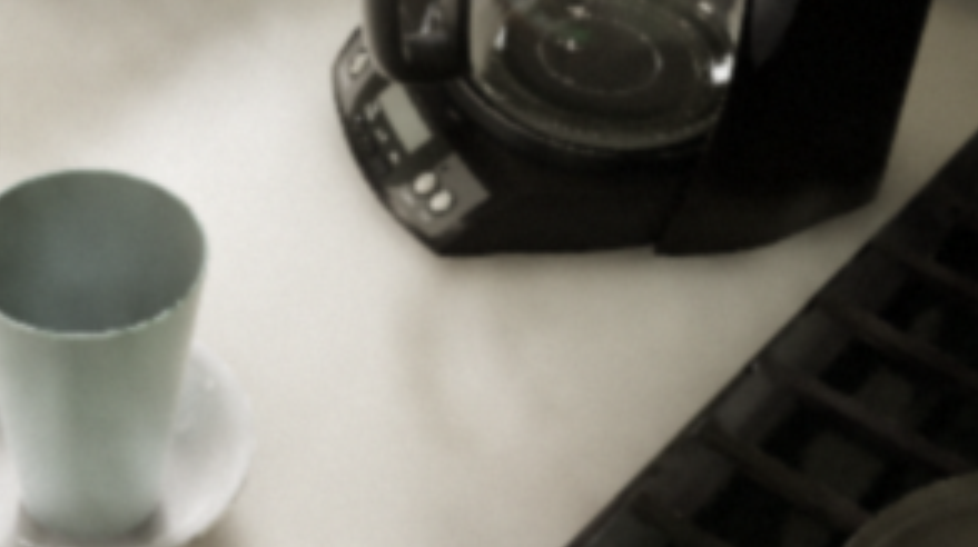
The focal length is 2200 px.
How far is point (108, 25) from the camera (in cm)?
110.0
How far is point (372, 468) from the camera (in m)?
0.892
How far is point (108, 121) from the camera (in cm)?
104.3
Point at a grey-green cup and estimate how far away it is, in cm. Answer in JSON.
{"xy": [108, 388], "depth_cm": 77.5}
